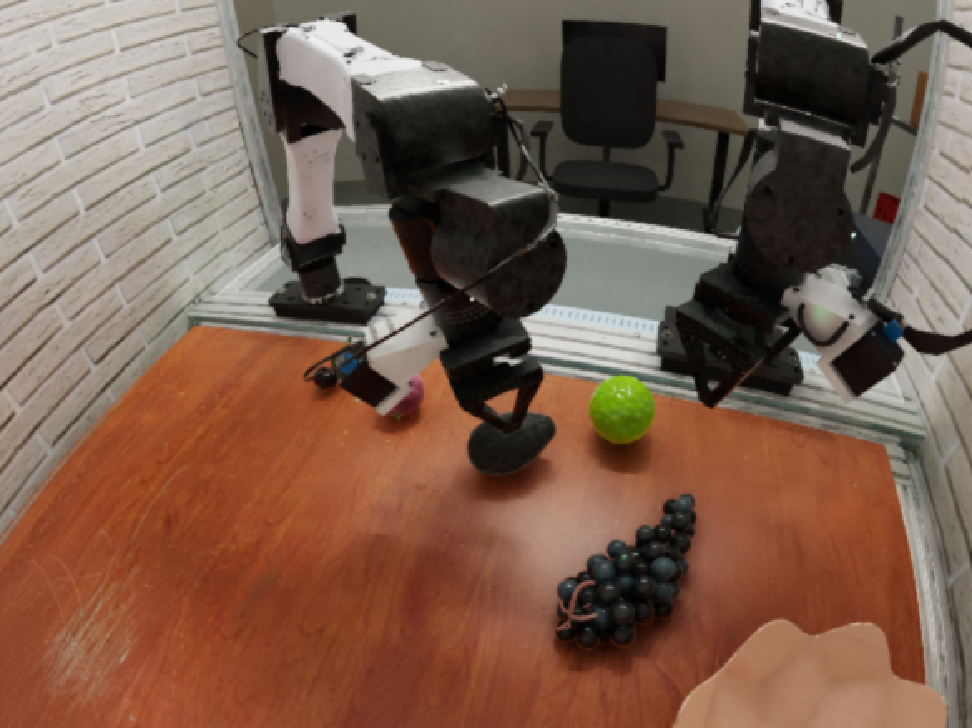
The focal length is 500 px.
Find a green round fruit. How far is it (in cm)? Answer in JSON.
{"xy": [622, 421], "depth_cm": 47.9}
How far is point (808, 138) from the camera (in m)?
0.166
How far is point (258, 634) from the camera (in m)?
0.399
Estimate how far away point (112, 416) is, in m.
0.636
